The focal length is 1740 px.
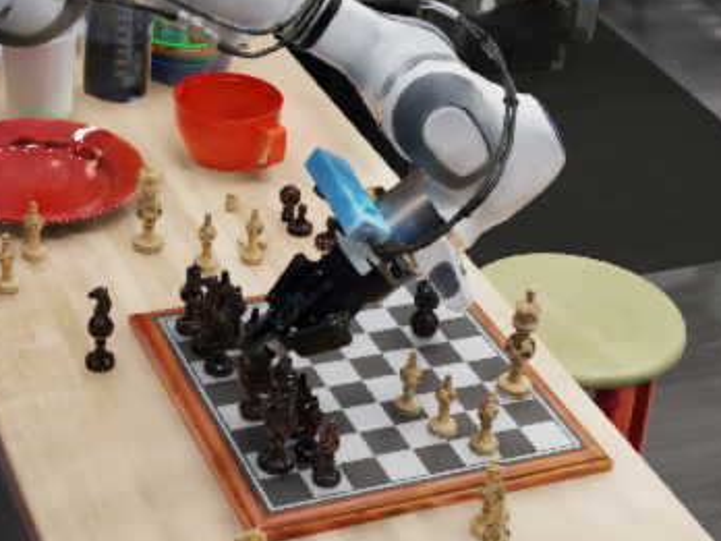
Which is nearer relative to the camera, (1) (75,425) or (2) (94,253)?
(1) (75,425)

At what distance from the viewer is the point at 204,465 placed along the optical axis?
5.453ft

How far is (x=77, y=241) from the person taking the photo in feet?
6.528

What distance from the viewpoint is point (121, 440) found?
168.3 centimetres

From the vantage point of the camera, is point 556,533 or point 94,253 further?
point 94,253

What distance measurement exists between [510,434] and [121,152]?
68.2 centimetres

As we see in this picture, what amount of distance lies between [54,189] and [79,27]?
409 mm

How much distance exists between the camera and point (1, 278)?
6.174 ft

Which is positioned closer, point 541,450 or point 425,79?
point 425,79

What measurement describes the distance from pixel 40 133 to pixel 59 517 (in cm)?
71.6

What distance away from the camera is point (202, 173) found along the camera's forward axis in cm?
215.6

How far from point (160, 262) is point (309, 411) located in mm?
410

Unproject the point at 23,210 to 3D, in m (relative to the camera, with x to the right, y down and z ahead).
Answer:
(-0.393, -0.070, 2.032)

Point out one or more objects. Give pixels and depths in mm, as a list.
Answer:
- red cup (243, 129): 2117 mm

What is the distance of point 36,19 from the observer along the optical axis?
132.4 cm

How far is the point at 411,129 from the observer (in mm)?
1509

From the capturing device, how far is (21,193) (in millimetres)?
2061

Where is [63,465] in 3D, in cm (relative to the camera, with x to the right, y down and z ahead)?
(-28.0, 18.3, 164.3)
